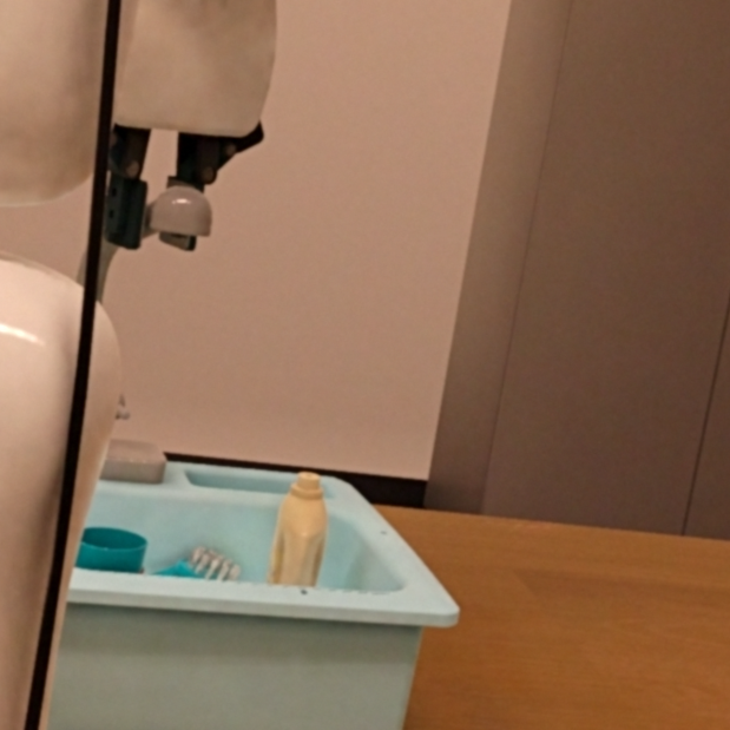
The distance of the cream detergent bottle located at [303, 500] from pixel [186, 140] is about 22.1 centimeters.
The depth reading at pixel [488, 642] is 134.0 centimeters.
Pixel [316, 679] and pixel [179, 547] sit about 18.0 centimeters from each other.
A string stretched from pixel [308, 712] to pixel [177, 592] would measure 11.0 centimeters.
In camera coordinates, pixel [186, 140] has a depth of 114.7 centimeters.
